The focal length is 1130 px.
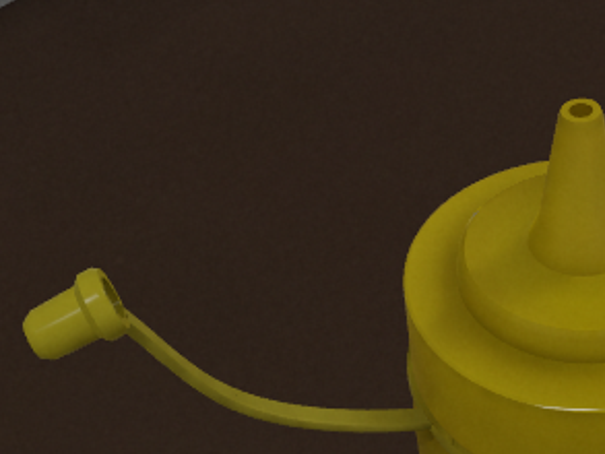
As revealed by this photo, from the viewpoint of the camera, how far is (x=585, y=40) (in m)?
0.54

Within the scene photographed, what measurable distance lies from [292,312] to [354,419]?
0.24 metres

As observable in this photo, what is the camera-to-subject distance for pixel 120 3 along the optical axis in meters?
0.63

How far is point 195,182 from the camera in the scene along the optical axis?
1.666ft

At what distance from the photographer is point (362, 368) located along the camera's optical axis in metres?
0.42

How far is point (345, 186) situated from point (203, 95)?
10.4 cm

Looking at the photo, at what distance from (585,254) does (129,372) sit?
0.879 ft

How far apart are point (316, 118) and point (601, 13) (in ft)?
0.47

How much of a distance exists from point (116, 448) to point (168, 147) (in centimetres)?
17.0

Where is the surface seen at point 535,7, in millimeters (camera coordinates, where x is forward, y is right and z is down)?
(564, 112, -107)

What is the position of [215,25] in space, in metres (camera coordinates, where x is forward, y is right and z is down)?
(0.598, -0.046, -0.107)

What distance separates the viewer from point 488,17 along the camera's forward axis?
56.4cm

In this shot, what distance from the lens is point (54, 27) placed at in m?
0.62

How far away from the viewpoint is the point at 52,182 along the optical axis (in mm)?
524

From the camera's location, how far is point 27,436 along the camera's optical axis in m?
0.42

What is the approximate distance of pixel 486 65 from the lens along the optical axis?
1.761 feet

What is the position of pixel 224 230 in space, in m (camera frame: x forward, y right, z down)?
(0.482, -0.033, 0.001)

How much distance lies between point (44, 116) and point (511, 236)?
398 mm
